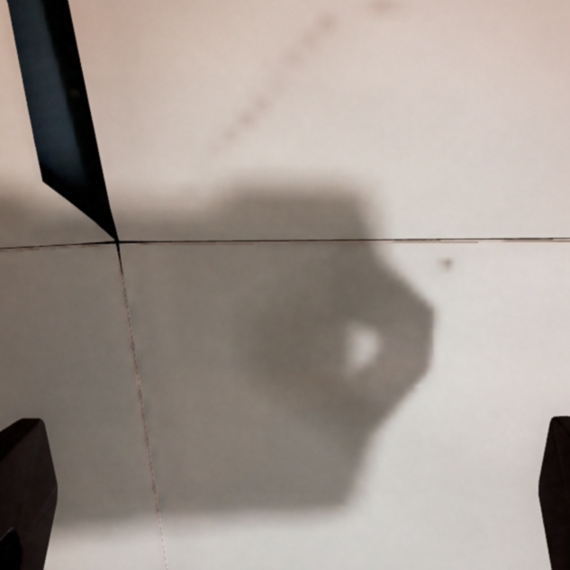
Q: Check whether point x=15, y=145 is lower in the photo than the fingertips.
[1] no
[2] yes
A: 1
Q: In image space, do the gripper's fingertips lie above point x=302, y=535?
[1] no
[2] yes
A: 2
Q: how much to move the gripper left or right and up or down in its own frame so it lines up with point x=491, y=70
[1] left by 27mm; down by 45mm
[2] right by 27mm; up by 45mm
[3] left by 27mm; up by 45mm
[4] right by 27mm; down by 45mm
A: 2
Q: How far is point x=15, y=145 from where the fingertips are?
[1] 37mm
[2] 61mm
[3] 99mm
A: 2
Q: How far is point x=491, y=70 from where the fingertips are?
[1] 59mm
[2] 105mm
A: 1
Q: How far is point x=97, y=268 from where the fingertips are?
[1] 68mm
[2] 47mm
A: 2
